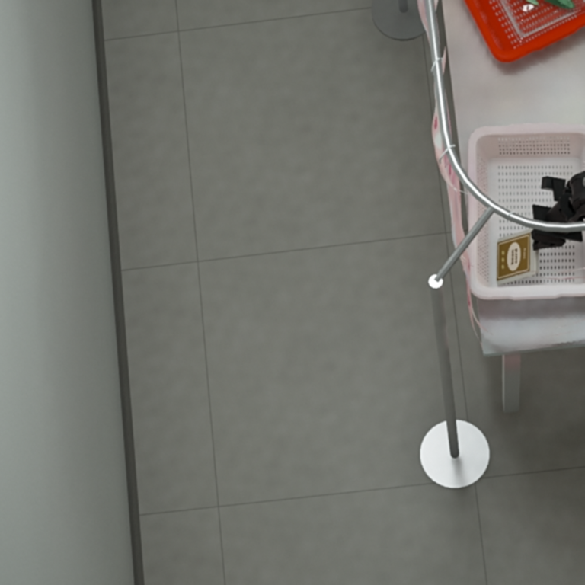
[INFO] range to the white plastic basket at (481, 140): 4.43 metres.
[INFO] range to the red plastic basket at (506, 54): 4.46 metres.
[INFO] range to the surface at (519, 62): 4.56 metres.
